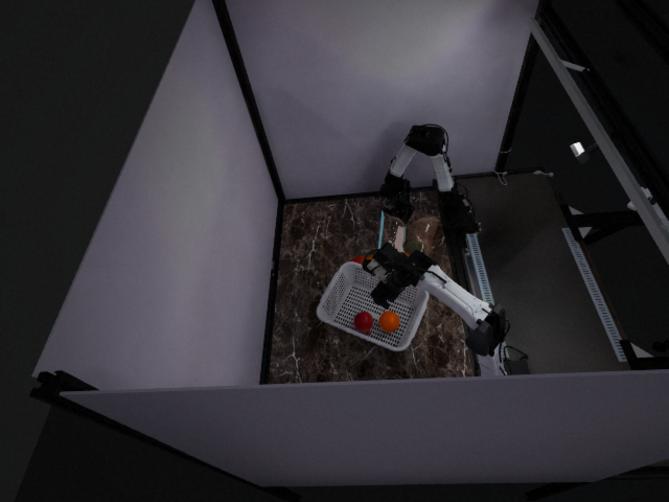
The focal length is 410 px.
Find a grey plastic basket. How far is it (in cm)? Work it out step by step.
Location: (348, 274)
Edges: (327, 286), (418, 324)
Size in pixels = √((418 - 327)² + (324 - 286)²) = 99 px
Physical size ≈ 35.6 cm
Distance from the camera = focal length × physical size / size in pixels = 410 × 35.6 / 99 = 147.4 cm
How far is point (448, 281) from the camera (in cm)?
102.2
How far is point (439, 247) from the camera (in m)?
1.681
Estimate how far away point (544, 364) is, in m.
1.354
